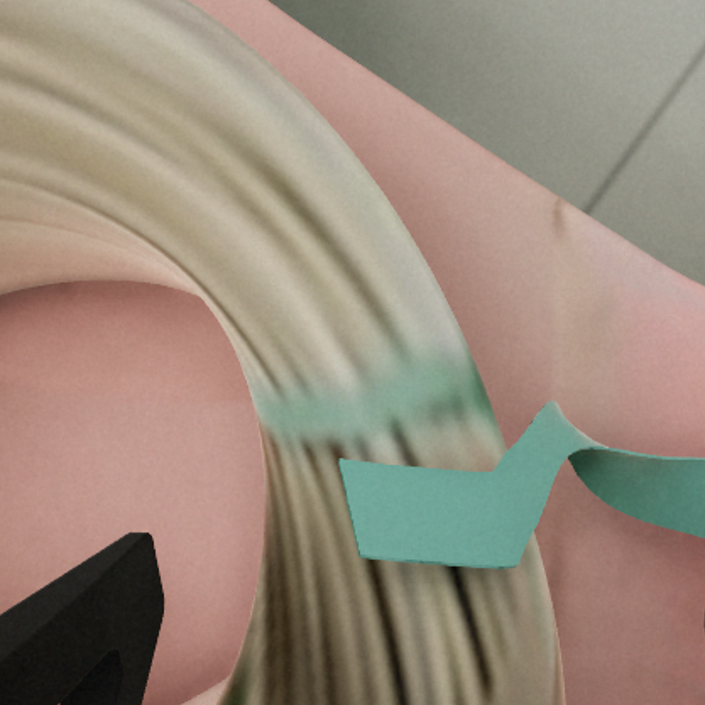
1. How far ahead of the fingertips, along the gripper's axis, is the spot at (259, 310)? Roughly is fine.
1 cm
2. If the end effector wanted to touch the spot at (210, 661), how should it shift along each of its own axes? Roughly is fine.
left by 4 cm, down by 5 cm, forward by 3 cm
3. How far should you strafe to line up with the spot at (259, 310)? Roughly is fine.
left by 2 cm
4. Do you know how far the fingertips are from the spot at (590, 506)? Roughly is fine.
6 cm
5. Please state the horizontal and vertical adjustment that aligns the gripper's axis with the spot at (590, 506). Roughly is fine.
right by 3 cm, down by 3 cm
